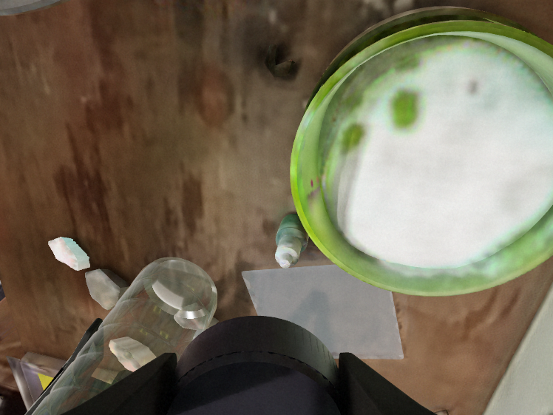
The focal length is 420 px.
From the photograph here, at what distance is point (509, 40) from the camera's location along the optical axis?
19.2 centimetres

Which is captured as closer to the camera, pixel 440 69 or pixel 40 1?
pixel 40 1

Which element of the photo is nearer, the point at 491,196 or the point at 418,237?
the point at 491,196

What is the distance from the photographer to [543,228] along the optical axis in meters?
0.243

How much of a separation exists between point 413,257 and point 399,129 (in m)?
0.085

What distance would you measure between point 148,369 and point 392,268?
0.715 ft

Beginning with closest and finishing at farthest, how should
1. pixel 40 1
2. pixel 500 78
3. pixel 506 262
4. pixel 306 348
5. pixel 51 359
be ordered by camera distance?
pixel 306 348
pixel 40 1
pixel 500 78
pixel 506 262
pixel 51 359

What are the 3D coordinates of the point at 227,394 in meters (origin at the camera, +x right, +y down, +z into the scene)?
(-0.009, 0.036, 0.080)

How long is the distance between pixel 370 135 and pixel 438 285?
104 mm

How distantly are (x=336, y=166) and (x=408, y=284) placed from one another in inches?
3.49

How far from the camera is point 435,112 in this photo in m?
0.244

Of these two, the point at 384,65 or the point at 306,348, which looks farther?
the point at 384,65

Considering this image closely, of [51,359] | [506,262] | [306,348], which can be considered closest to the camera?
[306,348]

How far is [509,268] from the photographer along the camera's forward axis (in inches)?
9.77

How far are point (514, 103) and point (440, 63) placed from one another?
46mm

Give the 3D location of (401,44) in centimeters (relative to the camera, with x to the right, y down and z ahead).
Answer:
(7.0, -9.1, 23.5)

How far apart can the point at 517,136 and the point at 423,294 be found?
10.6cm

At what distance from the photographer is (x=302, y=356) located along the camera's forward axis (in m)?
0.082

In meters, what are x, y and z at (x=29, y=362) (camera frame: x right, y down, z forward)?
(-0.280, 0.176, 0.474)

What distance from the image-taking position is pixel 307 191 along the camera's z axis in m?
0.258

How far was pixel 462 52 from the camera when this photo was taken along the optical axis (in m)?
0.230

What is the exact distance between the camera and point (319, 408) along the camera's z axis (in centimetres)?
8.1

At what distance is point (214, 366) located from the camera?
0.259 feet
